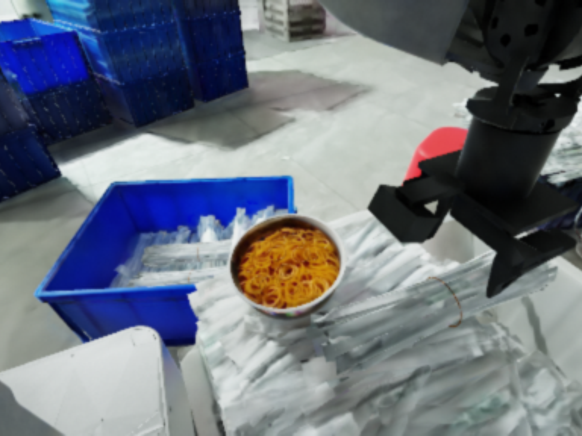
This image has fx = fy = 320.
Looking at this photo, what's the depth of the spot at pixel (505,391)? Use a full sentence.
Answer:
From the lens, the spot at pixel (505,391) is about 34.1cm away.
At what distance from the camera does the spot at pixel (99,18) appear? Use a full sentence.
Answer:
The scene depth at the spot at pixel (99,18) is 149.8cm.
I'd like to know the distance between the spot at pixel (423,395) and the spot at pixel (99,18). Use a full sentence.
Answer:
A straight line from the spot at pixel (423,395) to the spot at pixel (99,18) would be 186.4cm long.
